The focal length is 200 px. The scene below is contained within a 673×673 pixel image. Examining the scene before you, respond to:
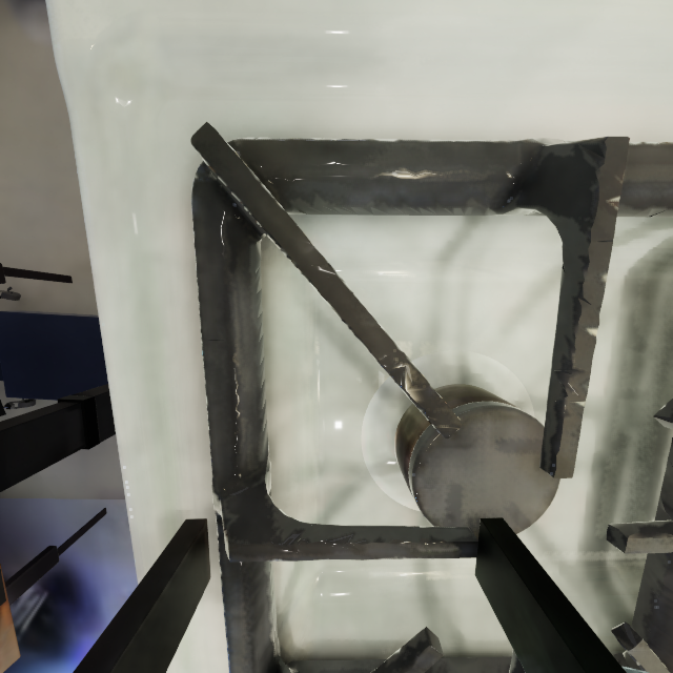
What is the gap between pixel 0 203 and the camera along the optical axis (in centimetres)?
93.4

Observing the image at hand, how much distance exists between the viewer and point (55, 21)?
0.064m

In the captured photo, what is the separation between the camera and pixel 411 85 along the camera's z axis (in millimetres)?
72

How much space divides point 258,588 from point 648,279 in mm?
251

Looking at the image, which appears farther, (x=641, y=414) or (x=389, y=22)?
(x=641, y=414)

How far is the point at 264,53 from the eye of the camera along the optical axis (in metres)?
0.068

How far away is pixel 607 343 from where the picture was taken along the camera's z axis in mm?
114

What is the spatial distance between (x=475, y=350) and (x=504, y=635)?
0.541 ft

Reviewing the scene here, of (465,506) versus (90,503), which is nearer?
(465,506)

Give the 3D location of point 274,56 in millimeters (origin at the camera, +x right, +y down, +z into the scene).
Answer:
(-21, -94, 68)

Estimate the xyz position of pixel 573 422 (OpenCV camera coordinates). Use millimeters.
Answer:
(68, 25, 58)

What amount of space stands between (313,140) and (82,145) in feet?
0.263

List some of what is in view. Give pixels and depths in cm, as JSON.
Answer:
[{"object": "stove grate", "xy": [347, 172], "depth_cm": 6.8}]

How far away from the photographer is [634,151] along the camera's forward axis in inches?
2.65

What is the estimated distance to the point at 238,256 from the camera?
2.84 inches

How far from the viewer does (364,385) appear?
0.115 meters

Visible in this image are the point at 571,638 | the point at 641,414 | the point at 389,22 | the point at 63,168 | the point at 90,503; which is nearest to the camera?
the point at 571,638

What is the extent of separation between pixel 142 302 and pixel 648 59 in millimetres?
201
